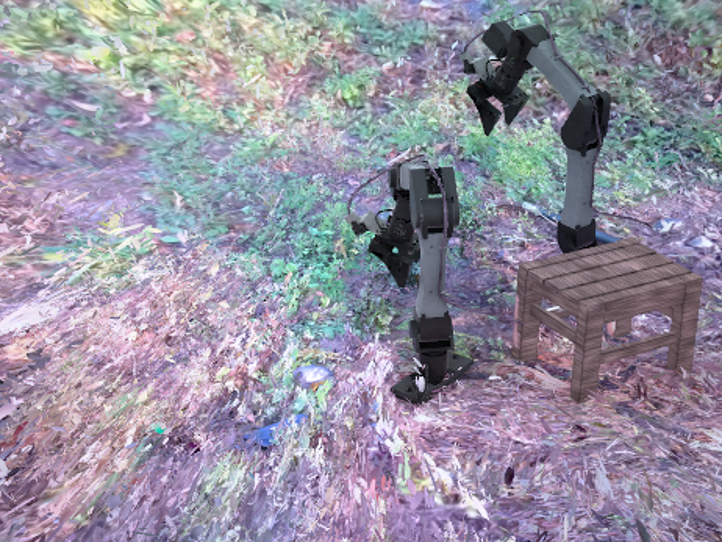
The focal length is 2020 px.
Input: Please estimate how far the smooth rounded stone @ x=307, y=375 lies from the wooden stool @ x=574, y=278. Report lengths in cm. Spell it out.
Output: sixty centimetres
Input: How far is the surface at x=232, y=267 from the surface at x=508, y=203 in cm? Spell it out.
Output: seventy-four centimetres
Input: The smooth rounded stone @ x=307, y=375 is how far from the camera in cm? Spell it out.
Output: four hundred thirty centimetres
